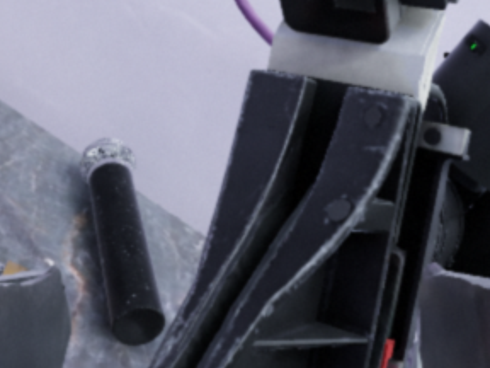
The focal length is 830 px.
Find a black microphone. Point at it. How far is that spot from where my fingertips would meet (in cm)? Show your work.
Where the fingertips would meet: pixel (240, 255), depth ≈ 10.9 cm
Black microphone: pixel (113, 155), depth ≈ 75.0 cm
Forward = object depth − fingertip depth = 75.0 − 10.9 = 64.1 cm
Right of the fingertips ≈ -13.8 cm
Down from the fingertips ≈ 5.0 cm
Total distance = √(forward² + right² + down²) = √(64.1² + (-13.8)² + 5.0²) = 65.8 cm
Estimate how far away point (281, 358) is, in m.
0.25
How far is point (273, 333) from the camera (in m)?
0.24
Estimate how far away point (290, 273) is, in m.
0.23
